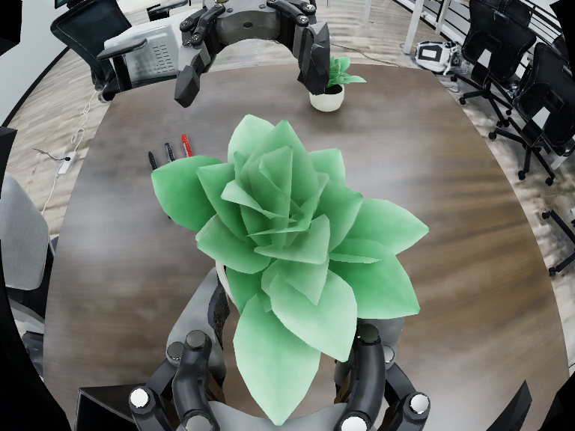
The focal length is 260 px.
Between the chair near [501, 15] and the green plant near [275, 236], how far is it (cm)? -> roughly 201 centimeters
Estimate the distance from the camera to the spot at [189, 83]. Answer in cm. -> roughly 17 centimeters
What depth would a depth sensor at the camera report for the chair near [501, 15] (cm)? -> roughly 91 centimeters
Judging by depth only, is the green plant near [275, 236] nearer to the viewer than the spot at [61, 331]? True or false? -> true
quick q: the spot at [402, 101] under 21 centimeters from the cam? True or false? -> false
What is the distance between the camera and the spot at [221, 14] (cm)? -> roughly 16 centimeters
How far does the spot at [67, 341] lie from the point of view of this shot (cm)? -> roughly 25 centimeters
